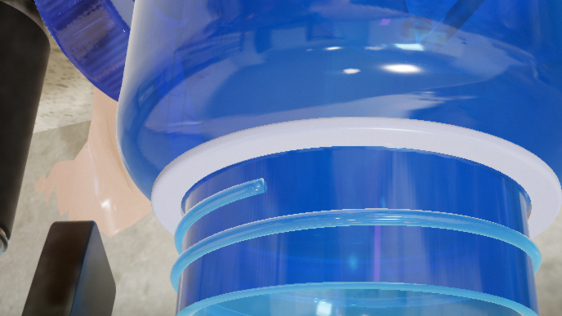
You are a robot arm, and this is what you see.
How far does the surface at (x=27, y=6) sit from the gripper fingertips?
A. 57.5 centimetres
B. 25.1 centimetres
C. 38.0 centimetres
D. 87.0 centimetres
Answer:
C
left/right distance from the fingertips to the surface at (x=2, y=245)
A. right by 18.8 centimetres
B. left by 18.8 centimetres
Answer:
B
